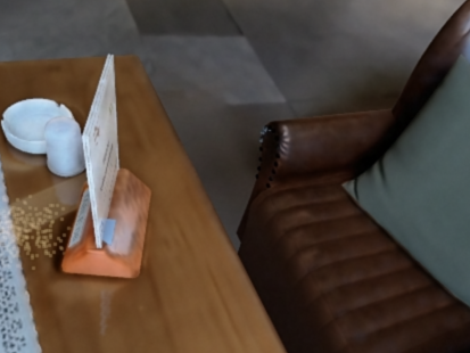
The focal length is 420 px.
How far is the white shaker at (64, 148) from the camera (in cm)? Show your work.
True span ≈ 7.7 cm
Edge pixels: (62, 116), (67, 176)
Span in pixels = √((67 − 62)² + (176 − 116)²) = 60 px
Distance = focal length × true span ÷ span in pixels = 420 × 7.7 ÷ 60 = 53.9 cm
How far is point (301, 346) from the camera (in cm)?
104.6
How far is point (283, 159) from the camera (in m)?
1.03
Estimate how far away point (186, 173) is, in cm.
59.2
